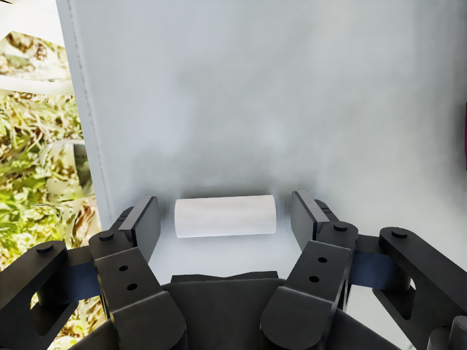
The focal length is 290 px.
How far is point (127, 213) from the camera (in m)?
0.136
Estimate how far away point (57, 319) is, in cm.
9.5
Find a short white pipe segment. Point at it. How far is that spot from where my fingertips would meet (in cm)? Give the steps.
Where the fingertips would meet: at (225, 210), depth ≈ 15.2 cm
Short white pipe segment: at (264, 216), depth ≈ 13.9 cm
Forward = object depth - fingertip depth = 13.9 - 15.2 = -1.3 cm
Right of the fingertips ≈ 1.9 cm
Down from the fingertips ≈ 0.1 cm
Total distance = √(forward² + right² + down²) = √((-1.3)² + 1.9² + 0.1²) = 2.3 cm
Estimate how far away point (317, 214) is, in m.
0.120
